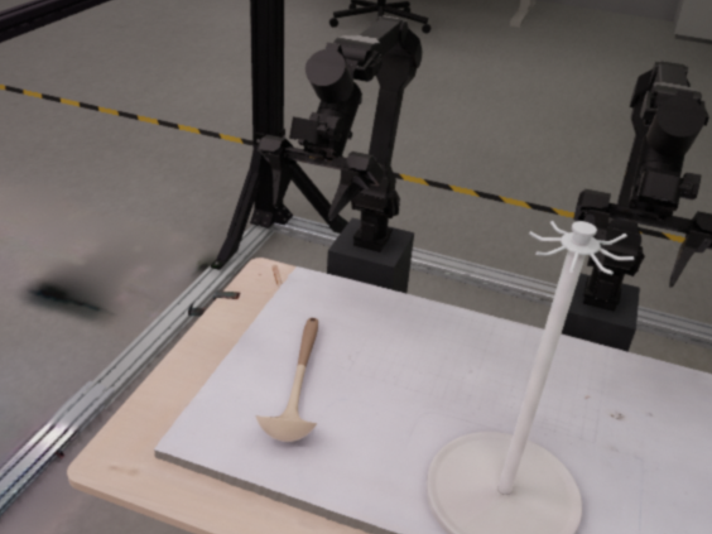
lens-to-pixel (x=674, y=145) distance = 93.9 centimeters
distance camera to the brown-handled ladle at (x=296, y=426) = 104.2 centimeters
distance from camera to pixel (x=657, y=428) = 114.7 centimeters
